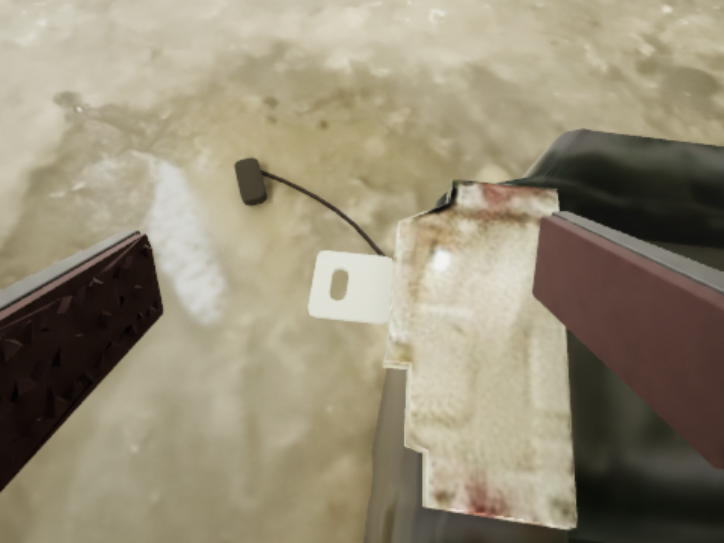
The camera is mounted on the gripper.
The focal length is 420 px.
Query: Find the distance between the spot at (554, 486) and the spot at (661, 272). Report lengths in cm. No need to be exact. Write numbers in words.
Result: nine centimetres
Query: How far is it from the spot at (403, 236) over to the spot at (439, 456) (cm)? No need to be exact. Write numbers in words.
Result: seven centimetres
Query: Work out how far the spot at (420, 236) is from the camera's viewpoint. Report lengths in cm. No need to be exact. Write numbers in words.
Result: fifteen centimetres
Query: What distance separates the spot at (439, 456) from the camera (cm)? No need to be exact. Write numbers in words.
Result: twelve centimetres
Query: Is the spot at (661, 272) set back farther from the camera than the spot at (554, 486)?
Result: no
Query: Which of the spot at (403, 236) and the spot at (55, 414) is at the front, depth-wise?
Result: the spot at (55, 414)
